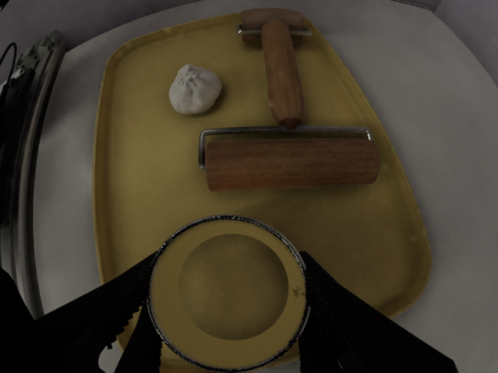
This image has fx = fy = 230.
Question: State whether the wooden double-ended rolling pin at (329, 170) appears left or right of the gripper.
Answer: right

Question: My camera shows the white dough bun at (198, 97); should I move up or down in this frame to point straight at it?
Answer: up

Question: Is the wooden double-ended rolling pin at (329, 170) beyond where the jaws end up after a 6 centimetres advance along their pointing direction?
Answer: no

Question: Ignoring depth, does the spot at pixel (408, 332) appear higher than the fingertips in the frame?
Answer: no

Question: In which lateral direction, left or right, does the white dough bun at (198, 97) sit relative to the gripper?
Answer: left

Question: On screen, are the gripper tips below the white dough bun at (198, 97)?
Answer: yes

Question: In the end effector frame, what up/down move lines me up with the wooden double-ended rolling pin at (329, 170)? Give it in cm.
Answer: up by 2.6 centimetres

